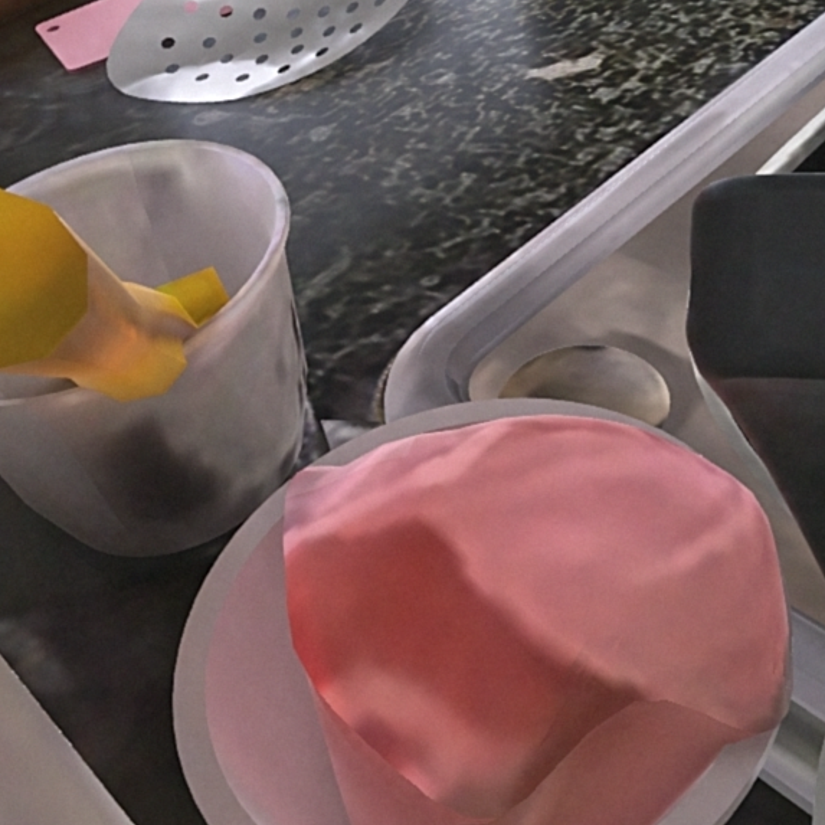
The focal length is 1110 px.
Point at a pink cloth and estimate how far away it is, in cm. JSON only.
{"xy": [497, 625], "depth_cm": 14.4}
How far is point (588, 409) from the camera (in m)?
0.193
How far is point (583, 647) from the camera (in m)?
0.142
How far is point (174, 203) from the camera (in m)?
0.261
